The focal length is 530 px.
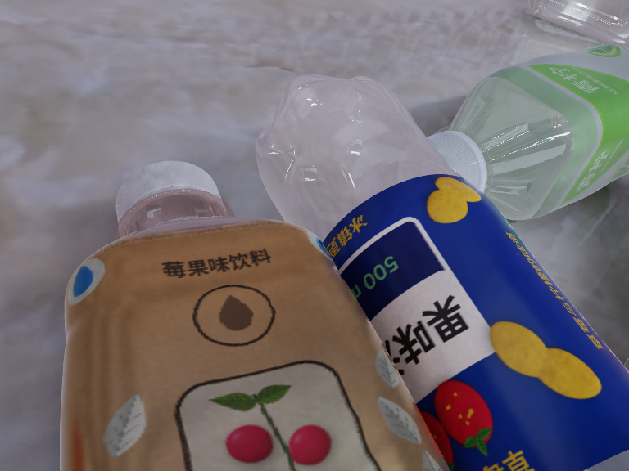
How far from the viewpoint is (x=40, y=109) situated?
22.9 centimetres

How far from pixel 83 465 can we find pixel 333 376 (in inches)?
1.59

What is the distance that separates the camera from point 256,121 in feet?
0.839

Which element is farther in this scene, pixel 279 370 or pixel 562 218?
pixel 562 218

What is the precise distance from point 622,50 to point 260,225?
23.1 centimetres

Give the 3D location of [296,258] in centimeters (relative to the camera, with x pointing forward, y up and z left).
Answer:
(11.2, -0.5, 0.4)

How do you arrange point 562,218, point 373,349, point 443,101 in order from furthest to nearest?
point 443,101, point 562,218, point 373,349

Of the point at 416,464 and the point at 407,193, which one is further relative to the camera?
the point at 407,193

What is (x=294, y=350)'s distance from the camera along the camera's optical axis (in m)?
0.094

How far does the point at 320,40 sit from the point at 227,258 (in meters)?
0.262

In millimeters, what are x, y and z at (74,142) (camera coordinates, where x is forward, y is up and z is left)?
(218, 38, 98)

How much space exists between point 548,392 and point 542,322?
0.052 feet

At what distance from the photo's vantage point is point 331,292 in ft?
0.352

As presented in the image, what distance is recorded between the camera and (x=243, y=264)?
0.109 metres

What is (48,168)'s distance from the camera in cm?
20.3

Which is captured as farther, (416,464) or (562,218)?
(562,218)

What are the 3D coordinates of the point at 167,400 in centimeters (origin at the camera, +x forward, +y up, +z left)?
(8.3, -2.6, 2.3)

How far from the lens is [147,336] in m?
0.092

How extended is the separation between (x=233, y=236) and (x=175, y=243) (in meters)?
0.012

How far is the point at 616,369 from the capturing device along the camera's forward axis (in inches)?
4.33

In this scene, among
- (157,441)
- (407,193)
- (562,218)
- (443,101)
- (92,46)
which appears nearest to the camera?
(157,441)

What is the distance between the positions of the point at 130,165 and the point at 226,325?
0.455 feet

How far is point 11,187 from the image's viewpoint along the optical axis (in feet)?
0.632
